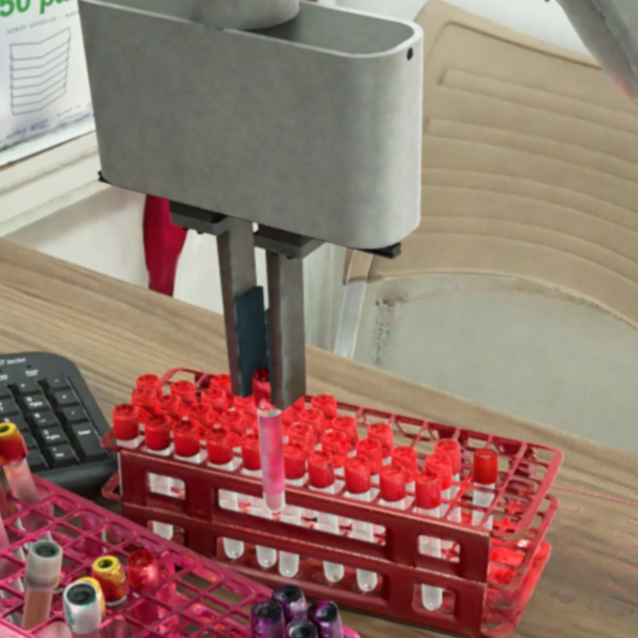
Please estimate how far the spot at (373,164) lies from the capped tube @ (18,473). A rough figure will do. 0.30 m
What's the distance from my viewpoint to the capped tube @ (18,473)? A rough figure will do. 0.94 m
So how far away from us is the spot at (539,492) in this picture? A rough figure will do. 0.97 m
Estimate the true distance between the spot at (539,492) and the spot at (333,96). A rough figure will do. 0.32 m
How far away does the spot at (373,164) sit from the point where this was shot? A rough figure will do. 0.75 m
Distance from the spot at (216,128) to the spot at (411,262)? A rough figure will do. 1.18 m
From where the camera sits, does the spot at (299,419) lie nearer than the spot at (216,128)? No
What is the true 3D distance from the spot at (299,419) to the spot at (30,486)? A rough figure will do. 0.15 m
